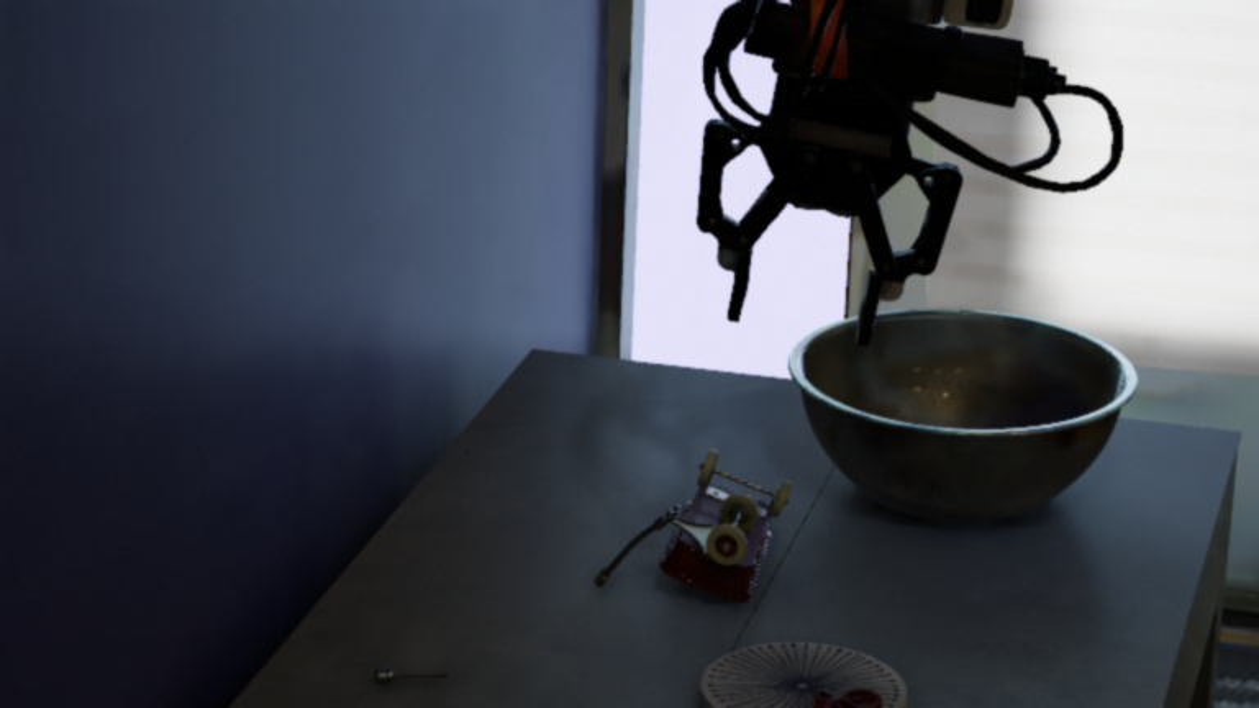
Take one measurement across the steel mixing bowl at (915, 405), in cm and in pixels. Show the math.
Actual size: about 17.4 cm
Opposite edges: (806, 414), (1119, 414)
Size in the image = 1119 - 806 = 313 px
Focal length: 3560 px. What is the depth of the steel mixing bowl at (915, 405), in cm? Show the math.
Distance = focal length * actual size / size in the image = 3560 * 17.4 / 313 = 197.9 cm
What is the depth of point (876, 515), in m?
2.009
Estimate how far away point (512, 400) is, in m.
2.161
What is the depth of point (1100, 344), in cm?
205.7
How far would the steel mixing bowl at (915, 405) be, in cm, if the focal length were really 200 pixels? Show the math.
Distance = focal length * actual size / size in the image = 200 * 17.4 / 313 = 11.1 cm
